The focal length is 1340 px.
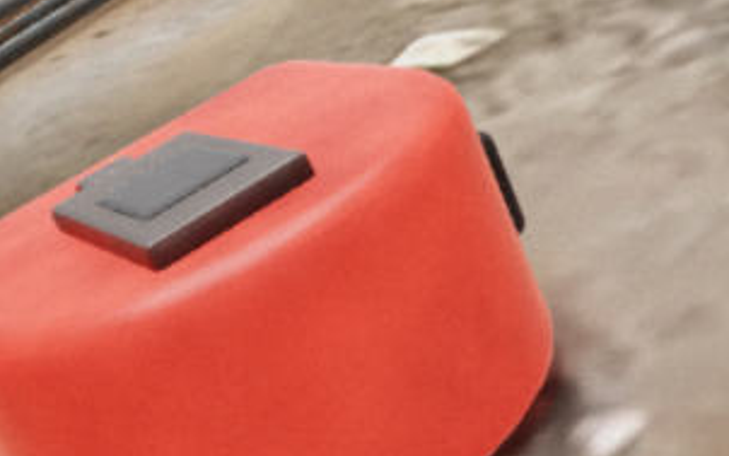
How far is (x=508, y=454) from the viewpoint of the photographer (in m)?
0.148

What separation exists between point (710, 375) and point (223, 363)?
0.054 metres

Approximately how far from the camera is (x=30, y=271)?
15.1 centimetres

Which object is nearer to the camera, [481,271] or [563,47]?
[481,271]

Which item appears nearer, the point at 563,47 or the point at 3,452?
the point at 3,452

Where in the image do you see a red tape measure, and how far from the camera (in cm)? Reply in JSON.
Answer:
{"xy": [382, 358], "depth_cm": 13.5}

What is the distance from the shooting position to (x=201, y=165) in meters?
0.148

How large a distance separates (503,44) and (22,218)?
13.6 cm

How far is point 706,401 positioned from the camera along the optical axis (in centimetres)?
14.1

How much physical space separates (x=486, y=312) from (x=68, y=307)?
43mm

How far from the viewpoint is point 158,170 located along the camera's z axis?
0.153 meters

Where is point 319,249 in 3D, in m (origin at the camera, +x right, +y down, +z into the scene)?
(-0.004, 0.002, 0.130)

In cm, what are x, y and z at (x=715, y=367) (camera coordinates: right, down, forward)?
(3.9, 1.5, 14.6)

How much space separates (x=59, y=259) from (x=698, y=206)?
0.285 ft

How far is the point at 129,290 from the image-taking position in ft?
0.433

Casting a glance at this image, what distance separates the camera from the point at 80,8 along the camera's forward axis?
1.843 feet

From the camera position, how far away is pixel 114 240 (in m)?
0.141
